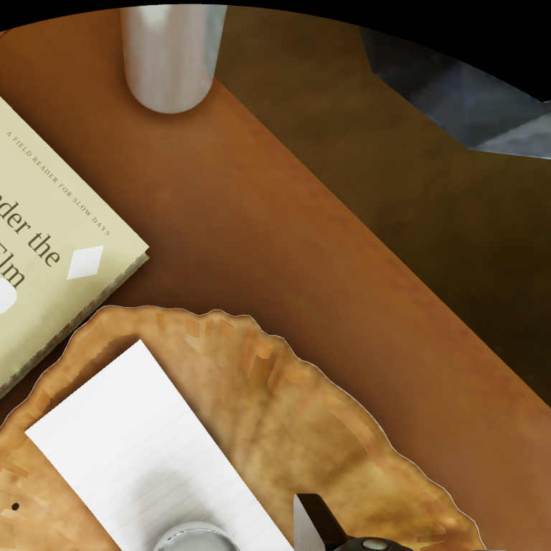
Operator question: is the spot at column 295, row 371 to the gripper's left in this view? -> nope
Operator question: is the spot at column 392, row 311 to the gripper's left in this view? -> nope
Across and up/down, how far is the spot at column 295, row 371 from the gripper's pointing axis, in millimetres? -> right 75; up 15
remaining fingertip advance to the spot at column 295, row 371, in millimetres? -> 206
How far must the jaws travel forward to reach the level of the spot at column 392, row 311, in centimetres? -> 25.9
